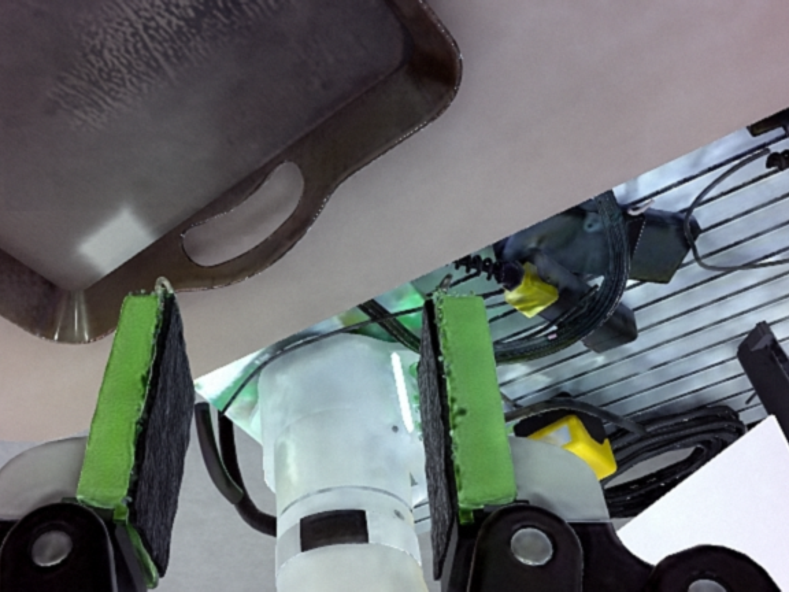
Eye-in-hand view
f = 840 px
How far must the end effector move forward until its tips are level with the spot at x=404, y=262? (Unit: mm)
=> Around 272 millimetres forward.
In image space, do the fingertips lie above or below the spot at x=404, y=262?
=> The fingertips appear below the spot at x=404, y=262 in the photo.
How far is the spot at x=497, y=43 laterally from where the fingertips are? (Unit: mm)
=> Something like 80 millimetres to the right.
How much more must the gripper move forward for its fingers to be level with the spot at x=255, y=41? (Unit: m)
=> Something like 0.263 metres.
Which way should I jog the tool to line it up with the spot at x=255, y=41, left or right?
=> I'd say left.
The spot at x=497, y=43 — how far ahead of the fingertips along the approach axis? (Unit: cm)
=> 27.3 centimetres forward.
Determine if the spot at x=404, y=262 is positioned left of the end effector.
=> nope
